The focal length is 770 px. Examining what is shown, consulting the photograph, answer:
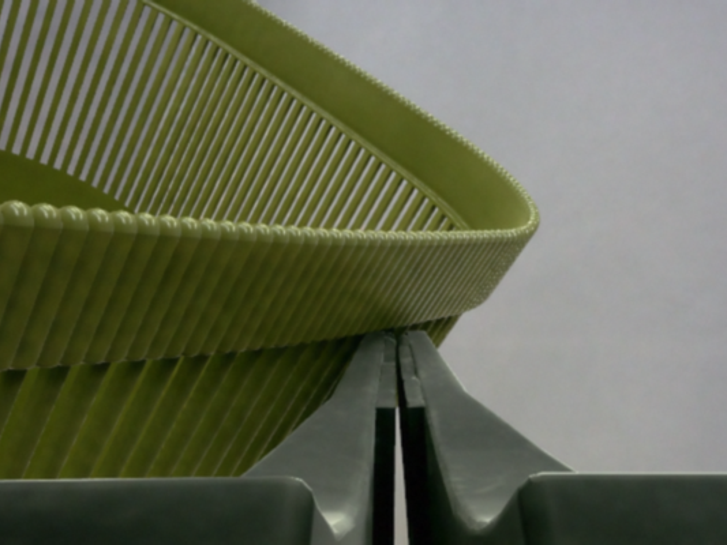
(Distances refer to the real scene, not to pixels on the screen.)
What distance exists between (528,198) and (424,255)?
0.261 ft

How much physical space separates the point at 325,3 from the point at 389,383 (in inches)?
32.60

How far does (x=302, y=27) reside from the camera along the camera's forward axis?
889mm

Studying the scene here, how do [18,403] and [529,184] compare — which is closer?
[18,403]

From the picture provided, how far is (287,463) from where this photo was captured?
0.083 m

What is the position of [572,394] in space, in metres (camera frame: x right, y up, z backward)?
(0.183, -0.107, -0.672)

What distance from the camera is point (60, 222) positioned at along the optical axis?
0.251ft

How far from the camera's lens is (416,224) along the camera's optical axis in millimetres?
242

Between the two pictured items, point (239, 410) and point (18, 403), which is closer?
point (239, 410)

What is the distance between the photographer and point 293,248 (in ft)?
0.336

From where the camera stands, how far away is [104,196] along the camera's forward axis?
32.8 cm

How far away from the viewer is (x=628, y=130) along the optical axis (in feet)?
2.192

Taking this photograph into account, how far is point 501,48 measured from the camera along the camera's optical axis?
2.446 ft

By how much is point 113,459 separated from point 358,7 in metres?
0.801

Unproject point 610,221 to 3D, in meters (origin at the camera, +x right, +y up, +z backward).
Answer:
(0.216, 0.045, -0.669)

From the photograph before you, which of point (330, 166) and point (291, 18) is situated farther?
point (291, 18)

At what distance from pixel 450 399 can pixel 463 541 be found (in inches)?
1.72

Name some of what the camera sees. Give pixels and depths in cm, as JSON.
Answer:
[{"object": "green basket", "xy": [150, 350], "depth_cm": 9.8}]
